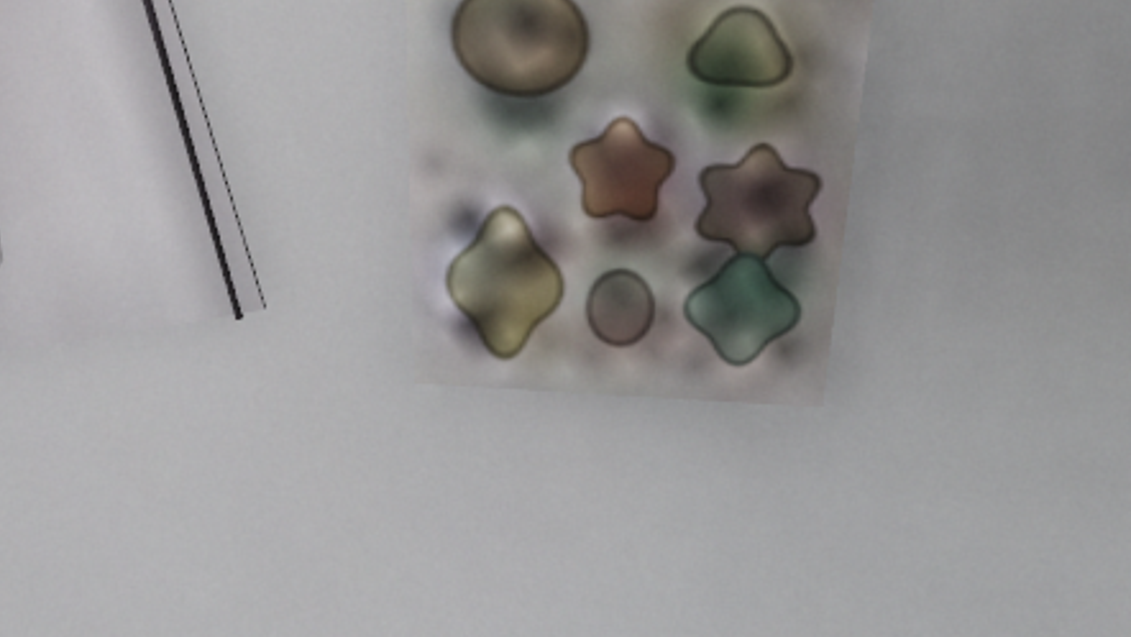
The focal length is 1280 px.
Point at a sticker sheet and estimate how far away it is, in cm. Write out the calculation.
Position in the image: (635, 165)
Edge pixels: (409, 154), (851, 183)
Size in the image = √((851 - 409)² + (183 - 154)²) = 443 px
Actual size ≈ 7.2 cm
Distance = focal length × actual size / size in the image = 1280 × 7.2 / 443 = 20.8 cm
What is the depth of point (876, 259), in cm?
21.6
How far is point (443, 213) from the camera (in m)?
0.211
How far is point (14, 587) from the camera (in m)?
0.245
